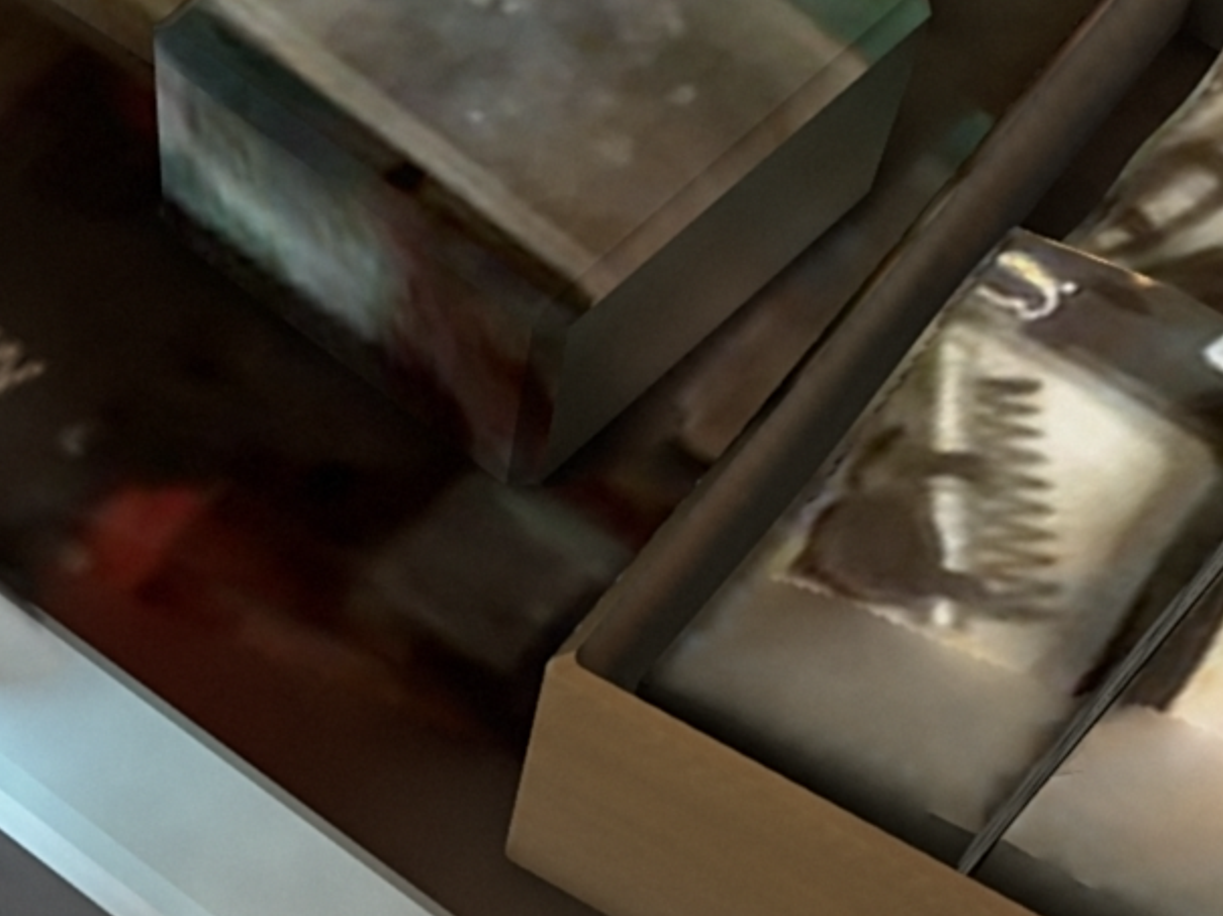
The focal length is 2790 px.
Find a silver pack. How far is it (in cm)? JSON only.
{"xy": [1044, 364], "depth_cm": 43.7}
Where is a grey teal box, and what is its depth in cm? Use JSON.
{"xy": [421, 41], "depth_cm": 46.3}
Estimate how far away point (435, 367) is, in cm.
47.5
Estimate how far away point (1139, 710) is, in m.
0.402
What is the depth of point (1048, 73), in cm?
44.3
